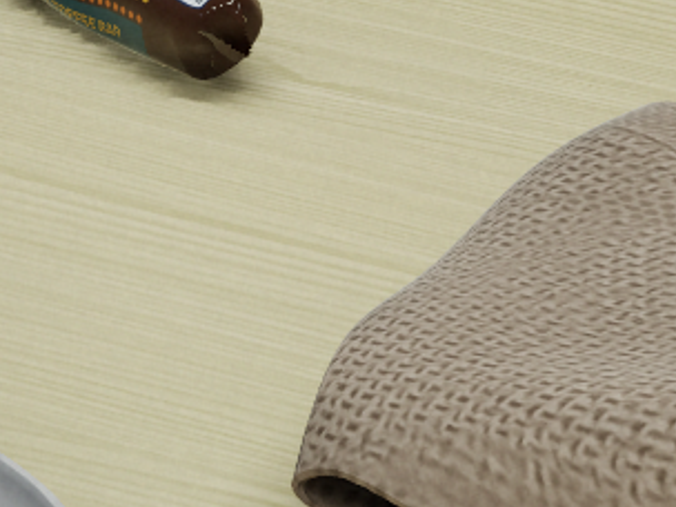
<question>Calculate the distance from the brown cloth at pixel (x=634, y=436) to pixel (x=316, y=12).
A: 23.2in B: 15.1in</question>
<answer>B</answer>
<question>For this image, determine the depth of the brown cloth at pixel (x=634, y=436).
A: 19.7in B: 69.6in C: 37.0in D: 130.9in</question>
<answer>C</answer>
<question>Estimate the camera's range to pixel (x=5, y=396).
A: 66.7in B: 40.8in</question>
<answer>B</answer>
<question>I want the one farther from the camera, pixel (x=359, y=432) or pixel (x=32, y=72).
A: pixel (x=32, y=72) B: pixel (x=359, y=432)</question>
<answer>A</answer>
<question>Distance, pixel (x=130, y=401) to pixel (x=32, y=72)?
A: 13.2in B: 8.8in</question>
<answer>B</answer>
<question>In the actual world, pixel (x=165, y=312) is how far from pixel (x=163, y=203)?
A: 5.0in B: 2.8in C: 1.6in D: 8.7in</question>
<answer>B</answer>
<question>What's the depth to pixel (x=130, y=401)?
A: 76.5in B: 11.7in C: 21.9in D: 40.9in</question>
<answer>D</answer>
